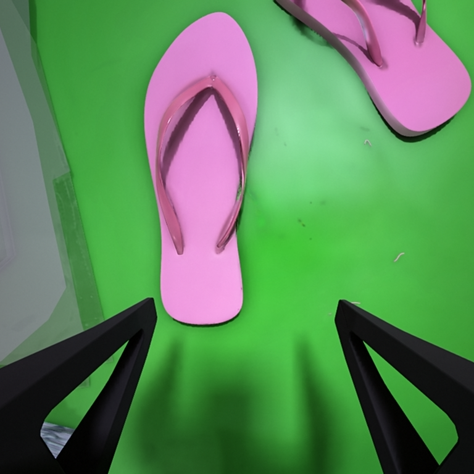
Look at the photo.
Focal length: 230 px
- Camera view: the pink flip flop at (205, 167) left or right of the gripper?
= left
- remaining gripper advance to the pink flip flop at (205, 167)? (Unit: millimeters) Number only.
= 110
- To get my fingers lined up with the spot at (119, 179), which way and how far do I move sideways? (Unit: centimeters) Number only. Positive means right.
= -11.5
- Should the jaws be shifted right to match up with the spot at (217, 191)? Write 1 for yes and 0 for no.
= 0
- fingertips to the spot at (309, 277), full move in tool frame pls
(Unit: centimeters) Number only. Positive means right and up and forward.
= (+5.9, -4.1, +8.6)
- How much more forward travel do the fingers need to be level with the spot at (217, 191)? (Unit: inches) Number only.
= 4.0
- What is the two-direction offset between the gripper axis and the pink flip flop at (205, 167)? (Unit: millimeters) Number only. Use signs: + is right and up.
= (-34, +53)
